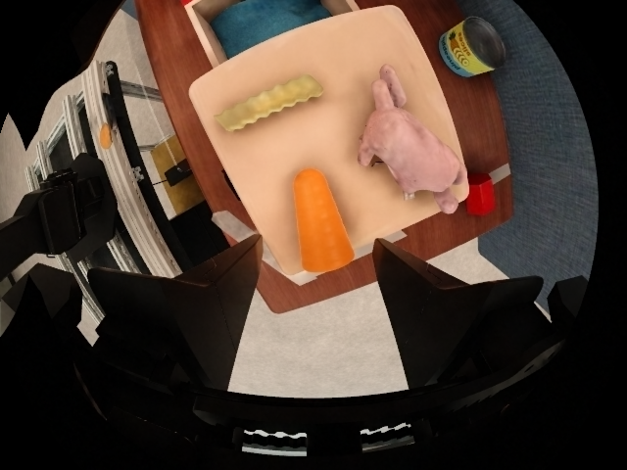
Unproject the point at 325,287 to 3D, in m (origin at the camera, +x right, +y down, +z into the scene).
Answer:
(0.016, 0.068, 0.290)

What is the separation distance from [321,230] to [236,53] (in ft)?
0.574

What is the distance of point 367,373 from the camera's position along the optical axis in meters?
1.422

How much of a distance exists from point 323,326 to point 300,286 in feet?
3.368

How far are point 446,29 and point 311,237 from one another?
12.04 inches

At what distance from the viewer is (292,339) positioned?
4.087ft

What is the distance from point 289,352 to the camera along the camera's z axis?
1.293 meters

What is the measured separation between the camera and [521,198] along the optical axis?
23.2 cm

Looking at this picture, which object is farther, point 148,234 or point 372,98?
point 148,234

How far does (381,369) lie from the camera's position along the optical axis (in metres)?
1.412

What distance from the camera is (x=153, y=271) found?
260mm

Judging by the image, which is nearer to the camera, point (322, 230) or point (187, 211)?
point (322, 230)

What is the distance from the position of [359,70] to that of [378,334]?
1.392 m

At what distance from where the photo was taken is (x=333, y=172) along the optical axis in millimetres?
134

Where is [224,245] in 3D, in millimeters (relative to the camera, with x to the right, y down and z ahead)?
(-220, 26, 535)

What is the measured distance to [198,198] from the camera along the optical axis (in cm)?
74.8

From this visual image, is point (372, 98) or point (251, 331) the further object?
point (251, 331)
